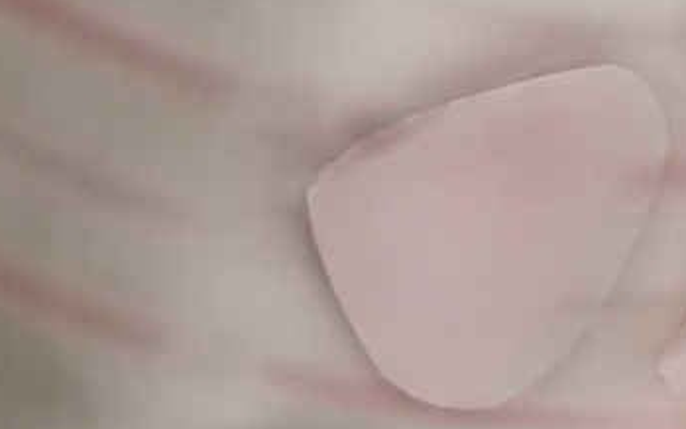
Seen from the camera, the pink petal at (439, 288) lies at a depth of 4 inches.
Pixel (539, 307) sits 4 inches from the camera.
The distance from the camera to pixel (455, 119) is 4 inches.
The z-distance from the camera to pixel (455, 313) is 4 inches.
The distance between the lens and pixel (675, 260) is 4 inches.
